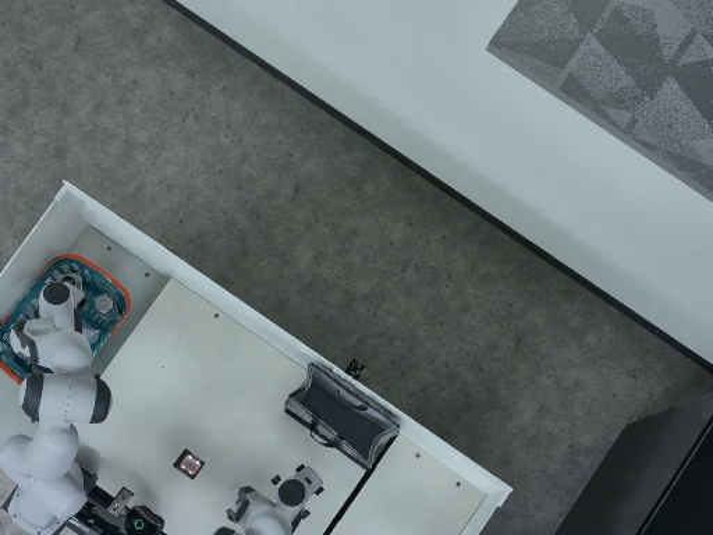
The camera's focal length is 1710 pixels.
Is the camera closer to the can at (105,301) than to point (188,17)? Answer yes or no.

Yes

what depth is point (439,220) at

Point (439,220) sits about 576 cm away.

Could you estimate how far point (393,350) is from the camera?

It's 568 cm away.

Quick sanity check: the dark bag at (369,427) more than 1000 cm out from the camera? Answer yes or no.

No

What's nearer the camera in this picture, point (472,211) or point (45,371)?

Point (45,371) is nearer the lens.

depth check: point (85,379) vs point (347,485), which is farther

Point (347,485) is further away.

